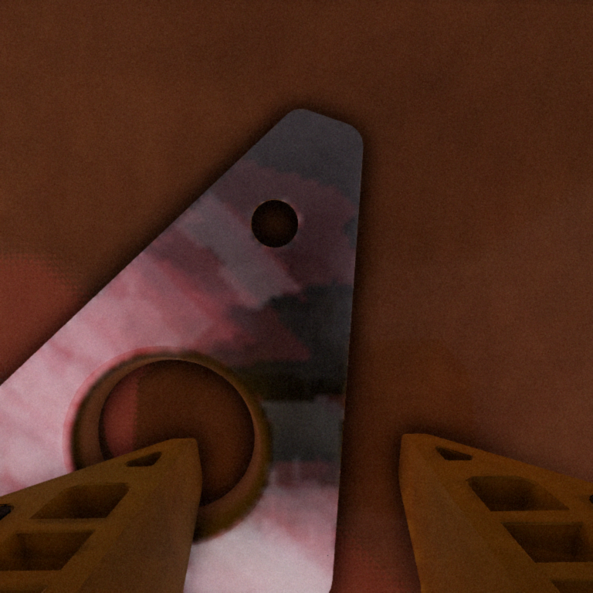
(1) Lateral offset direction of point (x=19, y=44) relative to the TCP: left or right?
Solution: left
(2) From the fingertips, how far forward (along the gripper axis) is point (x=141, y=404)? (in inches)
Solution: 0.2
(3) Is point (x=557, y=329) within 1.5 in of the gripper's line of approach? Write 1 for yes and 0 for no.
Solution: 0
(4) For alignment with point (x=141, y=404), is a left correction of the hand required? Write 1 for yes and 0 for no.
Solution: 1
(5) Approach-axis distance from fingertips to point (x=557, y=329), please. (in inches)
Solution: 0.4
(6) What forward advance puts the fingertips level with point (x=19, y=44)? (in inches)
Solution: 1.2
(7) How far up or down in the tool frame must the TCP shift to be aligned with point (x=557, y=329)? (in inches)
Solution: up 1.1
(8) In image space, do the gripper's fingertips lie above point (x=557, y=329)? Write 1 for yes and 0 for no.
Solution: 0
